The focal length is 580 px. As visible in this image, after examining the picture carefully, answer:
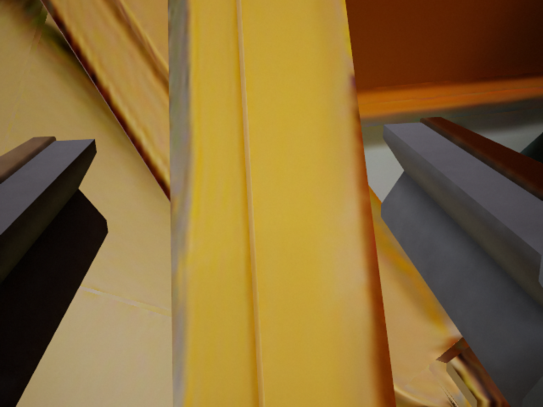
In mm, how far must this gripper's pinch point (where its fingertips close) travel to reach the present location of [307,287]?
63

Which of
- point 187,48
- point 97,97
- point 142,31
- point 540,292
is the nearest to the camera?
point 540,292

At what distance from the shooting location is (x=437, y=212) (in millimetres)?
95

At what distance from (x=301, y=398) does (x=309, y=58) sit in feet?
0.358

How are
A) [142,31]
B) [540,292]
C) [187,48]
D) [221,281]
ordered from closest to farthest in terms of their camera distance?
[540,292]
[221,281]
[187,48]
[142,31]

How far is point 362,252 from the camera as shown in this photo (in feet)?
0.575

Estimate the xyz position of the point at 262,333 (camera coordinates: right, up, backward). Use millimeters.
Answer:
(-3, -38, -166)

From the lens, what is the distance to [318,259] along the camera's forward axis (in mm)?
174

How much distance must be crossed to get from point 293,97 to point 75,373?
0.452ft

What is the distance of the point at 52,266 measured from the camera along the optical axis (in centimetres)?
8.7

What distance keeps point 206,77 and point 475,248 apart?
5.69 inches

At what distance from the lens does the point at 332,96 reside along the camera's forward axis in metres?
0.192

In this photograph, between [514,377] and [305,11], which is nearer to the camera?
[514,377]

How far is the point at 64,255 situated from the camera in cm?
9.2

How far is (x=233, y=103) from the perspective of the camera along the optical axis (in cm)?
20.3

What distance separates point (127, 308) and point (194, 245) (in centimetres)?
6.8

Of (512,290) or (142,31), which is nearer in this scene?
(512,290)

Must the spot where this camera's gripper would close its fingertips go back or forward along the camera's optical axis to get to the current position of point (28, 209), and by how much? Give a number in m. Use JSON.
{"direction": "back", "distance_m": 0.045}

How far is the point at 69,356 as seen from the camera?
0.754ft

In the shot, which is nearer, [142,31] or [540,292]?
[540,292]

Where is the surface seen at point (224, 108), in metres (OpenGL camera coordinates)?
(-0.017, 0.033, -0.202)

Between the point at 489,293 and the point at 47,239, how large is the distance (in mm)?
66

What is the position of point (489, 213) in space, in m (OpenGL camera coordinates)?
(0.025, -0.001, -0.066)

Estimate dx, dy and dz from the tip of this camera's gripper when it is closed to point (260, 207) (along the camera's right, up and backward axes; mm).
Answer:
(2, -8, -59)

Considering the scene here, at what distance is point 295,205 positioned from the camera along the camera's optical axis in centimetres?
17.9

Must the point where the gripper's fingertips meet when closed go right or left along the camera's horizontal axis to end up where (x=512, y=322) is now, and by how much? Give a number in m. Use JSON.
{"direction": "right", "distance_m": 0.034}

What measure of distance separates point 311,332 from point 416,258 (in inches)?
3.08
